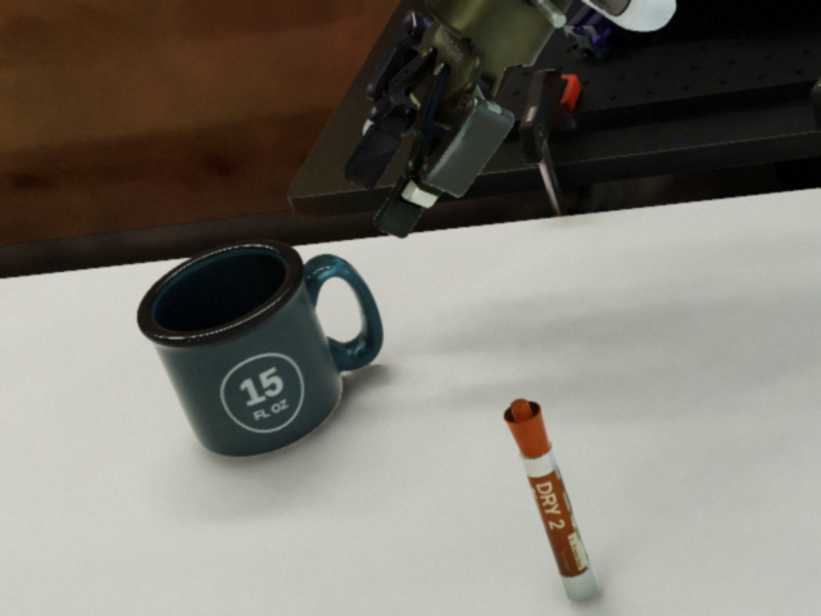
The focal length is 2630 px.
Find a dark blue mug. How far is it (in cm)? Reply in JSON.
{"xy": [262, 399], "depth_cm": 153.3}
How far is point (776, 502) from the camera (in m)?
1.365
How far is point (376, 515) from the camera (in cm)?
146.9
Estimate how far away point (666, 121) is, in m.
1.708
